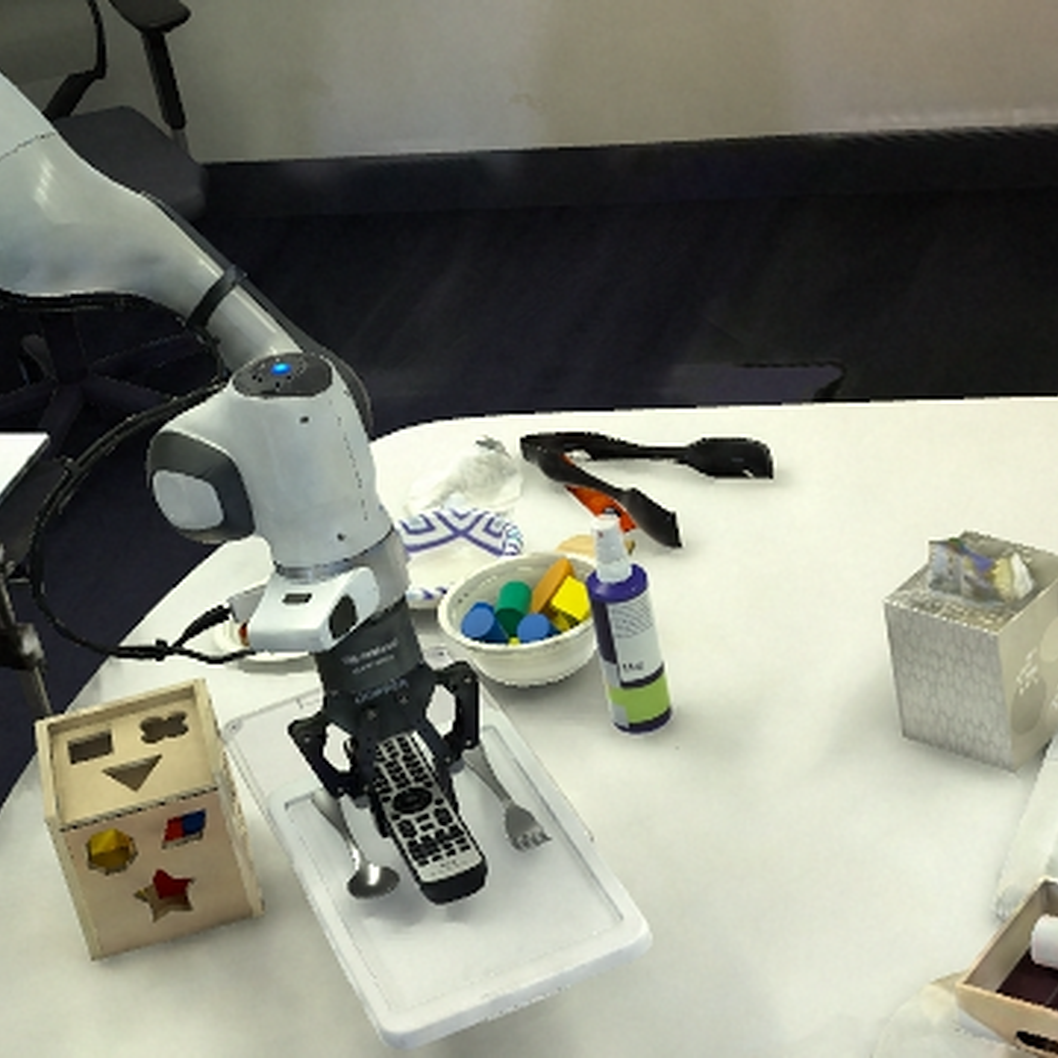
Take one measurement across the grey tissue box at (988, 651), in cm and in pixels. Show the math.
Physical size ≈ 19.0 cm
Opposite edges: (976, 531), (1001, 769)
Size in the image = sqrt((1001 - 976)^2 + (769 - 531)^2) = 239 px
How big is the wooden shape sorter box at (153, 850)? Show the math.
Physical size ≈ 19.7 cm
Opposite edges: (112, 700), (177, 937)
Size in the image = sqrt((177 - 112)^2 + (937 - 700)^2) = 246 px
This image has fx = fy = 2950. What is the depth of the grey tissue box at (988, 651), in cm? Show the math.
Distance from the camera = focal length * physical size / size in the image = 2950 * 19.0 / 239 = 234.5 cm
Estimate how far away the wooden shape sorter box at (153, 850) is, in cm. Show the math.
Distance from the camera = focal length * physical size / size in the image = 2950 * 19.7 / 246 = 236.2 cm
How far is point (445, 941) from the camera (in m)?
2.04
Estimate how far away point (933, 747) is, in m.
2.33
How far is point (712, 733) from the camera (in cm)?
240.7
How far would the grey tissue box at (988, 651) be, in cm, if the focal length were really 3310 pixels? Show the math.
Distance from the camera = focal length * physical size / size in the image = 3310 * 19.0 / 239 = 263.1 cm
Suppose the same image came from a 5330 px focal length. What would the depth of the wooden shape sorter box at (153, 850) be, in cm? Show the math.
Distance from the camera = focal length * physical size / size in the image = 5330 * 19.7 / 246 = 426.8 cm
